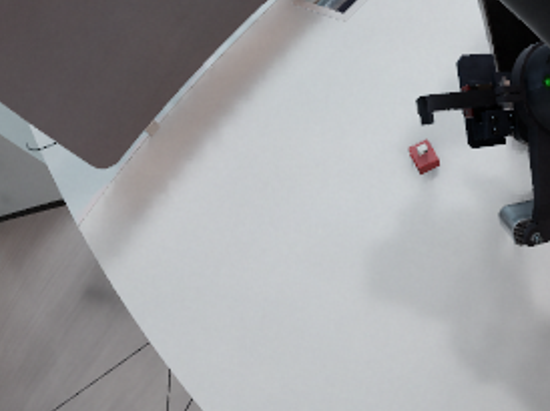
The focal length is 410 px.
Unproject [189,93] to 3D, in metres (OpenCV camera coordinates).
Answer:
(-0.138, -0.175, 0.630)

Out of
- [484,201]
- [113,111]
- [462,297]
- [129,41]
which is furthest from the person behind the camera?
[113,111]

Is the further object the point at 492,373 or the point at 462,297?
the point at 462,297

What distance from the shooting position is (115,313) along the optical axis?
1.509m

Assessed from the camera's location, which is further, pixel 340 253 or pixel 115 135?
pixel 115 135

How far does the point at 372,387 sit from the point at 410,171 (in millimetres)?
227

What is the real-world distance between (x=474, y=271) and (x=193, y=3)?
1.649 ft

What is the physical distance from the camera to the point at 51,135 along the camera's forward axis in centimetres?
50.5

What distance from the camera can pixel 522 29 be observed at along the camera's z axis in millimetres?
306

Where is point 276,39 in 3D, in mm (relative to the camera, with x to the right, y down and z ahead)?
(-3, -253, 597)

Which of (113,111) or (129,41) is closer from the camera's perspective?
(129,41)

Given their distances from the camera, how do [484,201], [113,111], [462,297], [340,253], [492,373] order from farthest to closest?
[113,111]
[340,253]
[484,201]
[462,297]
[492,373]

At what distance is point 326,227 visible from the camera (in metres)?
0.441

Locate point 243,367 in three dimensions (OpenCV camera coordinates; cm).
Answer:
(-3.6, 17.3, 41.9)

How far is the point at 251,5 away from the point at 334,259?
42.7 cm

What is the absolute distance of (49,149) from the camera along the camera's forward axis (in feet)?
2.519

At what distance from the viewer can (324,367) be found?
38.3 cm

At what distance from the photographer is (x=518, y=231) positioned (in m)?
0.226

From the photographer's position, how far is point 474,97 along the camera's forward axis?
21.6cm

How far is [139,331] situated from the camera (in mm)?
1427

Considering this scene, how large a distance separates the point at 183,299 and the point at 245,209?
0.133 metres

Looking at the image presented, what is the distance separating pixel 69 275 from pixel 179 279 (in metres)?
1.484

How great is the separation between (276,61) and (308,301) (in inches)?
13.72
